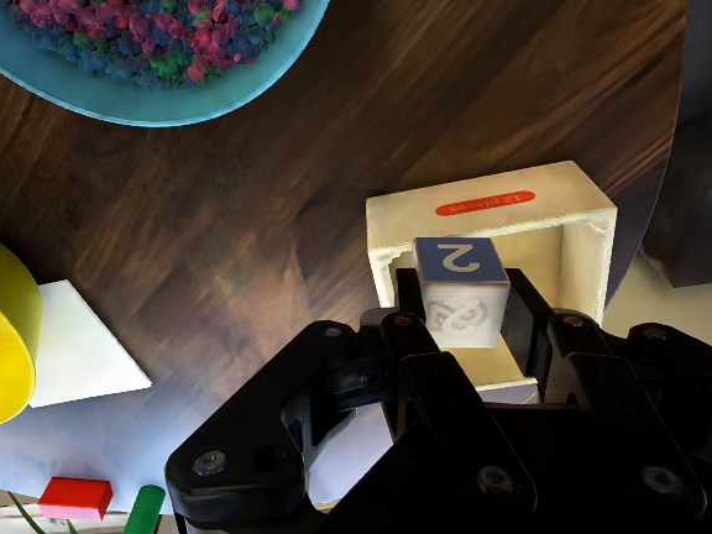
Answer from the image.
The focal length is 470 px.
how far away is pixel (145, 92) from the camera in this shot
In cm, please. 21.6 centimeters
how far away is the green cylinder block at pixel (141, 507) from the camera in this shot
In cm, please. 48.9 centimeters
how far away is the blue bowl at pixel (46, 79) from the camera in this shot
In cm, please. 20.2 centimeters
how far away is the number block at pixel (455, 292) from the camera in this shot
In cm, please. 15.3 centimeters
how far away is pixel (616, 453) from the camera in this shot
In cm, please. 7.7 centimeters
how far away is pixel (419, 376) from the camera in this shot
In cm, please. 9.5 centimeters
